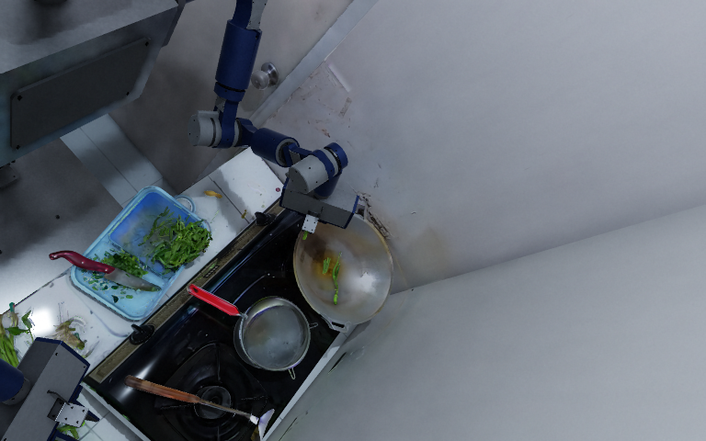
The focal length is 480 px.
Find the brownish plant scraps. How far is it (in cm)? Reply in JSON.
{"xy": [67, 336], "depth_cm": 102.6}
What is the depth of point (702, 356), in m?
0.57
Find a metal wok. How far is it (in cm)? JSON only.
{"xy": [356, 271], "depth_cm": 131.6}
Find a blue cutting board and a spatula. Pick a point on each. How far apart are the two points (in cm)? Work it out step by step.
Blue cutting board: at (161, 214), depth ≈ 119.6 cm
Spatula: at (133, 384), depth ≈ 95.3 cm
Offset in the image plane ≈ 34.3 cm
Depth offset = 119.6 - 95.3 = 24.3 cm
Straight-line distance = √(offset in the image plane² + depth offset²) = √(34.3² + 24.3²) = 42.0 cm
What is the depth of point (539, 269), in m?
1.00
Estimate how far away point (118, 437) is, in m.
1.03
